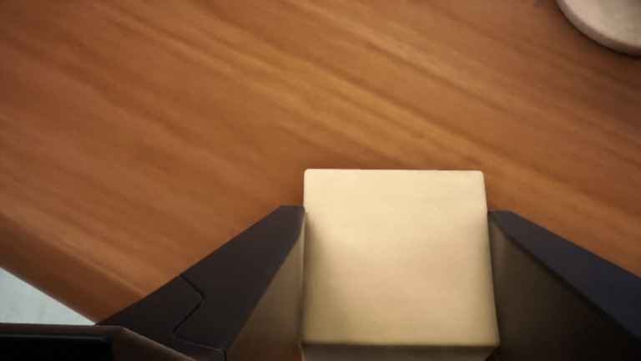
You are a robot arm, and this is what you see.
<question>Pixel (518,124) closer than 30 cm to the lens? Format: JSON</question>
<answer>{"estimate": true}</answer>
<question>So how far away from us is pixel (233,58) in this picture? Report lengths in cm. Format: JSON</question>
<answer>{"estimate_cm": 15.5}</answer>
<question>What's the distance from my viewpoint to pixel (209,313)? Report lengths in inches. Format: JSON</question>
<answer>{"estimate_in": 2.7}</answer>
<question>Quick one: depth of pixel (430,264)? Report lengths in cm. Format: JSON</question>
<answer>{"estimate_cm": 10.3}</answer>
